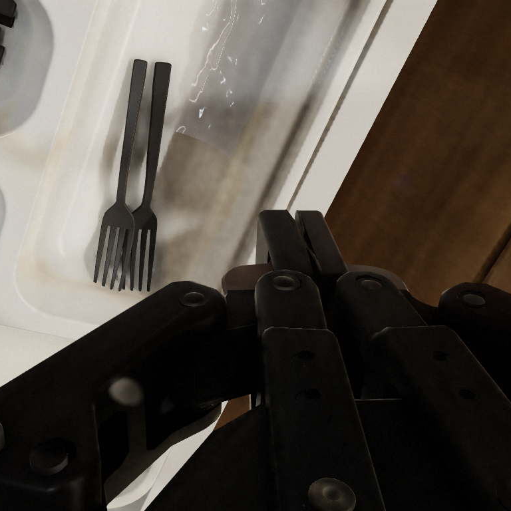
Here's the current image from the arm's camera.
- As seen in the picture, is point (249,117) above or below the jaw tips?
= Above.
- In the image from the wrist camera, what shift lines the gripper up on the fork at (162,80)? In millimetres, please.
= left 36 / up 20
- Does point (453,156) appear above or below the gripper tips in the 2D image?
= Above.
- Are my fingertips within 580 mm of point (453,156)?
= Yes.
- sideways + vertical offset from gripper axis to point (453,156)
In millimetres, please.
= right 138 / down 48
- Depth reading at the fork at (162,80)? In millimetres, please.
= 265
